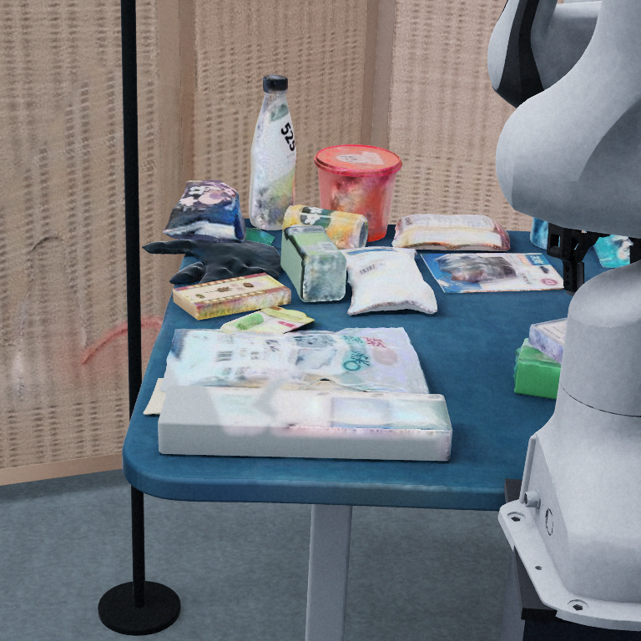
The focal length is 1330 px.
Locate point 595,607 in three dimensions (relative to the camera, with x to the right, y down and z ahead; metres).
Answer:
(0.221, 0.230, 1.072)

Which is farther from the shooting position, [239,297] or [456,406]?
[239,297]

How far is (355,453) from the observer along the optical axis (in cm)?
129.0

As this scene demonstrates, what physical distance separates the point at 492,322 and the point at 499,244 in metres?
0.240

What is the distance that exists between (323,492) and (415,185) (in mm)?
1526

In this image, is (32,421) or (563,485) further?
(32,421)

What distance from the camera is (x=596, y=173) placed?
3.351 ft

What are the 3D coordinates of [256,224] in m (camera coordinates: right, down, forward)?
(-0.089, -0.134, 1.867)

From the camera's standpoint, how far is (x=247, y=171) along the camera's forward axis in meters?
2.497

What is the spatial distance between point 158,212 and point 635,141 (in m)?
1.501

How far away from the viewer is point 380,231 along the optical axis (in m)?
1.845

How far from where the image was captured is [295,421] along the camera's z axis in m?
1.283

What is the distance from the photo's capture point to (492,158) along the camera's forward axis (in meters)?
2.659

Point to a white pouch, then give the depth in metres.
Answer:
[395,277], 1.629 metres

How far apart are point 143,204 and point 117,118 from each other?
0.167m

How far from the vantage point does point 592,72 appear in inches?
39.24

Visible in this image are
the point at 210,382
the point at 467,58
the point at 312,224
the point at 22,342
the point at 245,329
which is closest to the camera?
the point at 210,382

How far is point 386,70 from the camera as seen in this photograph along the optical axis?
2628 mm
